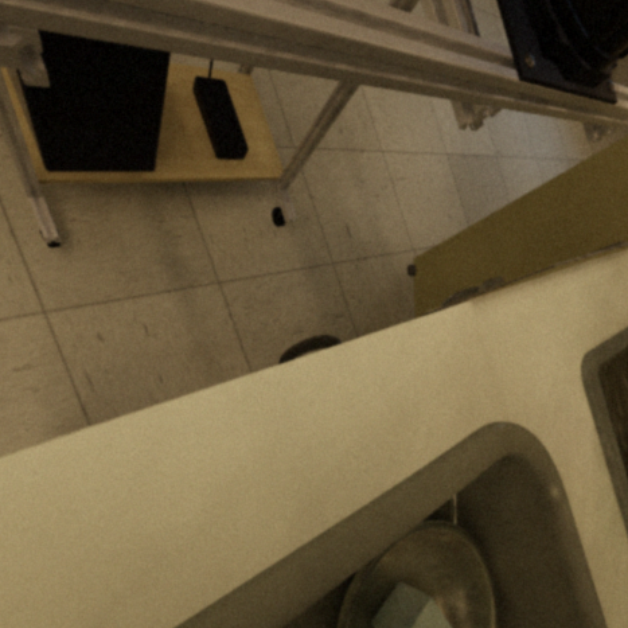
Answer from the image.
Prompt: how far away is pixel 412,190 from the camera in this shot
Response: 1198 millimeters

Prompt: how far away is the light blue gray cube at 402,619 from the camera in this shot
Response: 137 millimeters

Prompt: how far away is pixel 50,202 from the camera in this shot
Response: 731 millimeters

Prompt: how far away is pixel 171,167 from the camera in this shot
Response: 757 millimeters

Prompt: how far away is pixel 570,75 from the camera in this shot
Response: 248 millimeters

